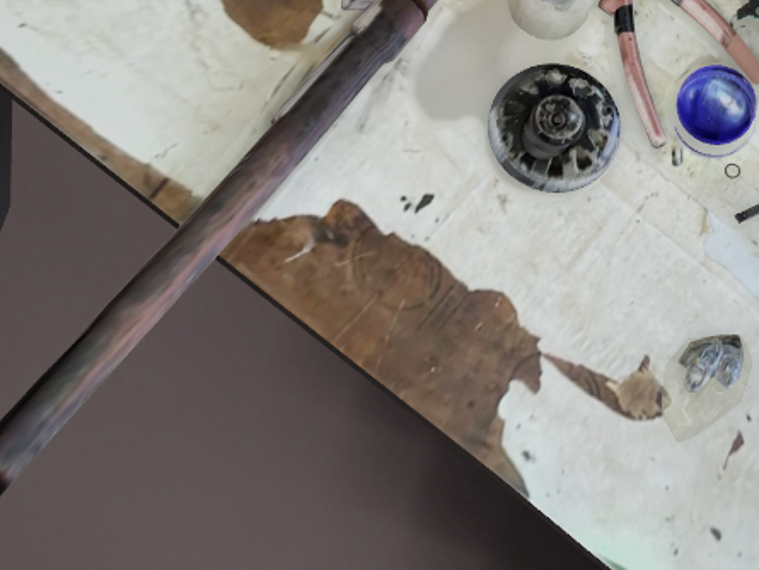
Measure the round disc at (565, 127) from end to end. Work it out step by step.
Real span: about 12.3 cm
Edge pixels: (487, 127), (620, 127)
Apparent span = 620 - 487 = 133 px
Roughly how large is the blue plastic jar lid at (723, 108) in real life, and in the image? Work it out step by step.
Real span: about 7.4 cm
Edge pixels: (680, 87), (751, 122)
Apparent span = sqrt((751 - 680)^2 + (122 - 87)^2) = 79 px
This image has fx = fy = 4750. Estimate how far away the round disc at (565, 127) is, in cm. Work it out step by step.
Distance = focal length * real span / apparent span = 4750 * 12.3 / 133 = 439.3 cm
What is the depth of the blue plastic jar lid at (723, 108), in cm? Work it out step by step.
Distance = focal length * real span / apparent span = 4750 * 7.4 / 79 = 444.9 cm
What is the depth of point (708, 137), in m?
4.423
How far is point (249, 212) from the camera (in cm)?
430.9
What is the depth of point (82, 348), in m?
4.264
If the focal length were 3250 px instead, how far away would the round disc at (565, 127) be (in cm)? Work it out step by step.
Distance = focal length * real span / apparent span = 3250 * 12.3 / 133 = 300.6 cm
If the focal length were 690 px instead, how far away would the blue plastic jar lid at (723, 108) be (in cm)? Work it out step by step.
Distance = focal length * real span / apparent span = 690 * 7.4 / 79 = 64.6 cm
